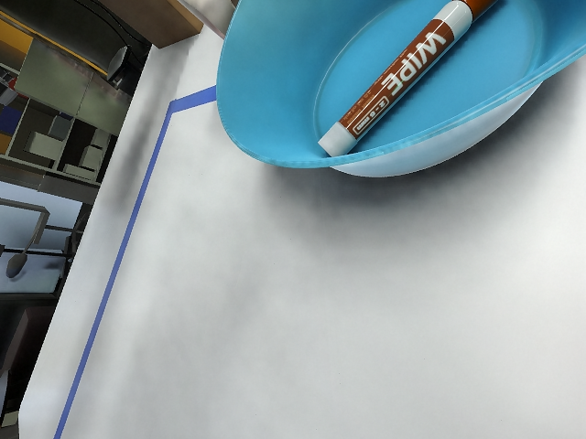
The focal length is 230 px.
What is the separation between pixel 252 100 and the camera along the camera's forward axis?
13.8 centimetres

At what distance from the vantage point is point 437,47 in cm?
11.4

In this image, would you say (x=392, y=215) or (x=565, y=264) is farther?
(x=392, y=215)

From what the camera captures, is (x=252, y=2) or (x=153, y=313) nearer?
(x=252, y=2)

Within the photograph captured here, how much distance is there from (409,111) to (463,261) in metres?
0.085

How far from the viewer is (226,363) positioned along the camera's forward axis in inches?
6.55

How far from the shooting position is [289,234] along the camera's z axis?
0.528ft

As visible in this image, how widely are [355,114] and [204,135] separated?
8.03 inches

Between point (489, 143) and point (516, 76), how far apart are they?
0.032 m

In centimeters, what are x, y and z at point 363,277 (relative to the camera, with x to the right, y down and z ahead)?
(3.8, 3.2, 12.4)

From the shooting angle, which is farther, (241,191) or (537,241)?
(241,191)

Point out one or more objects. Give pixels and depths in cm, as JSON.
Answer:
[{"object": "brown marker", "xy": [451, 28], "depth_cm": 11.1}]

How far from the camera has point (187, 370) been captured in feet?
0.622

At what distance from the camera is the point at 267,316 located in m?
0.155

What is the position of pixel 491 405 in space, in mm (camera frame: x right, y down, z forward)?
(74, 70, 86)

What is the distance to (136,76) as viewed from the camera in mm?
1082

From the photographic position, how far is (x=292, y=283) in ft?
0.491
